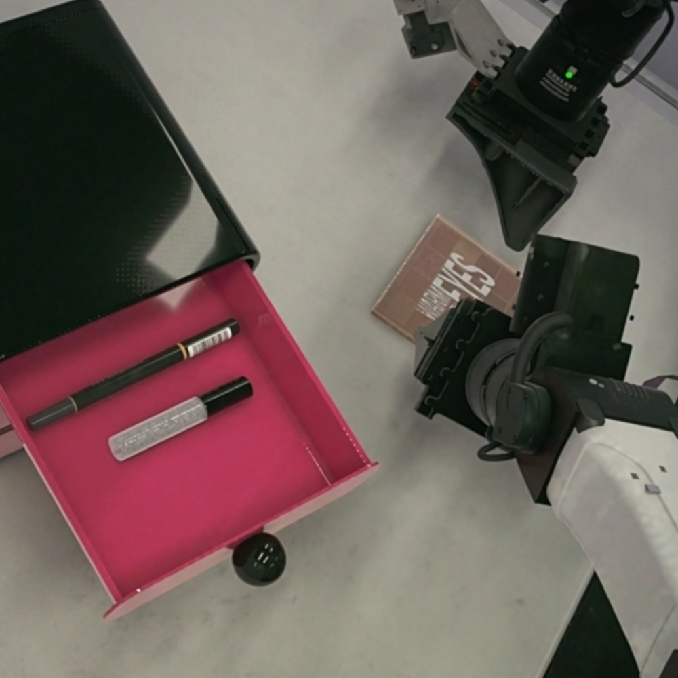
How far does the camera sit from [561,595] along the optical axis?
3.538 ft

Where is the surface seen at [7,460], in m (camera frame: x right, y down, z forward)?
(-0.214, 0.078, 0.988)

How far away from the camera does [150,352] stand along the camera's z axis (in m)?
0.905

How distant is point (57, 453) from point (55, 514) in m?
0.134

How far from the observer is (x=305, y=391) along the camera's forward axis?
90.3 centimetres

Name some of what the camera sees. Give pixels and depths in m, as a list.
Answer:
- long dark makeup pencil (126, 380): 0.882 m

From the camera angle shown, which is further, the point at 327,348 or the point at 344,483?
the point at 327,348

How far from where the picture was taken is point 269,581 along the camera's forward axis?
0.839 meters

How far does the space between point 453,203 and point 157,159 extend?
0.352 m

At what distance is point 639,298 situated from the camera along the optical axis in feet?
3.978

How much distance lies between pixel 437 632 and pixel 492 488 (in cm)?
11.8

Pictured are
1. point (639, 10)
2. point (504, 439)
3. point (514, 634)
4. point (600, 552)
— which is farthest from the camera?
point (514, 634)

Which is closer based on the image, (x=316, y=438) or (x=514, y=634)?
(x=316, y=438)

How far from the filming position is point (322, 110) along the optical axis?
1.189 meters

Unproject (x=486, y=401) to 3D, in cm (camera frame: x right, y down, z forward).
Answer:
(8.6, 3.6, 89.0)

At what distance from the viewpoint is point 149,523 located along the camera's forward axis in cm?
86.1

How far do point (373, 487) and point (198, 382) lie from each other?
206 millimetres

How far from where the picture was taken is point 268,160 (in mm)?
1153
